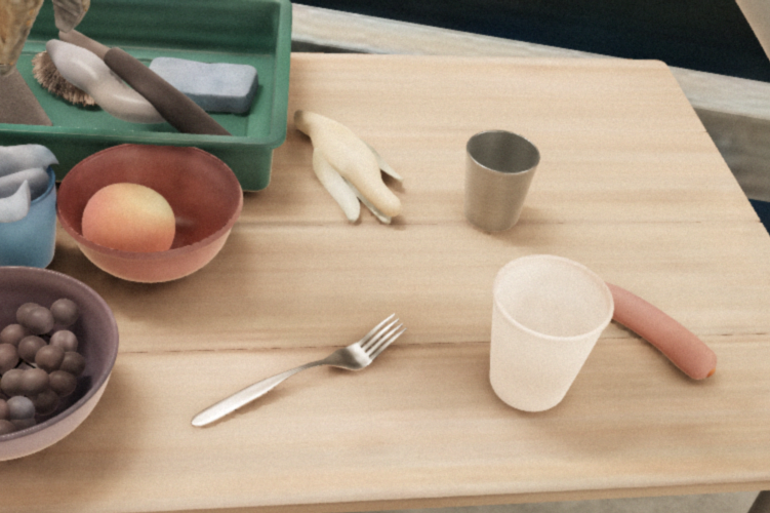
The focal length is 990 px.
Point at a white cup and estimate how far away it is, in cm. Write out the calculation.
Location: (559, 305)
Opposite edges: (549, 408), (554, 255)
Apparent span = sqrt((554 - 549)**2 + (408 - 255)**2) = 153 px
Physical span ~ 11.6 cm
Distance from the camera = focal length * physical span / apparent span = 990 * 11.6 / 153 = 75.1 cm
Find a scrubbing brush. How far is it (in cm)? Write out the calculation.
Location: (88, 79)
Opposite edges: (123, 120), (145, 65)
Apparent span = sqrt((145 - 123)**2 + (120 - 65)**2) = 59 px
Physical span ~ 5.6 cm
Distance from the camera = focal length * physical span / apparent span = 990 * 5.6 / 59 = 94.0 cm
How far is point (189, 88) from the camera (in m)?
0.988
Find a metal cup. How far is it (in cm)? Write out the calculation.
Location: (492, 163)
Opposite edges: (495, 231), (505, 130)
Apparent span = sqrt((505 - 495)**2 + (231 - 130)**2) = 101 px
Physical span ~ 9.2 cm
Distance from the camera = focal length * physical span / apparent span = 990 * 9.2 / 101 = 90.2 cm
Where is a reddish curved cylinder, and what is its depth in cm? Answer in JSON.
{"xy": [697, 360], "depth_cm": 78.4}
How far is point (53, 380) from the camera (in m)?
0.686
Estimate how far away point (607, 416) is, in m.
0.762
